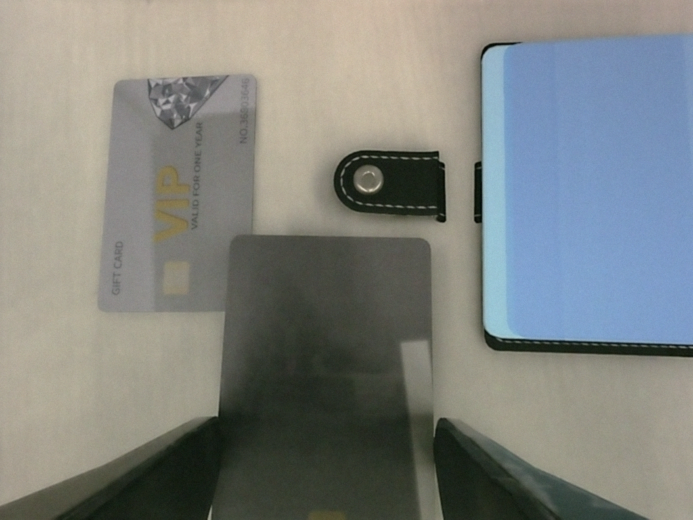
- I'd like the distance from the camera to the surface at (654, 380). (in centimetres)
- 14.7 cm
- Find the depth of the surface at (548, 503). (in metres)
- 0.062 m
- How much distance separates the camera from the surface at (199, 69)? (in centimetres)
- 17.7 cm
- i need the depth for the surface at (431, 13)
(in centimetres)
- 17.1 cm
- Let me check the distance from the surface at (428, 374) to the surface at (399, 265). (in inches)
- 1.1 in
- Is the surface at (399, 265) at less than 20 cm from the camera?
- Yes
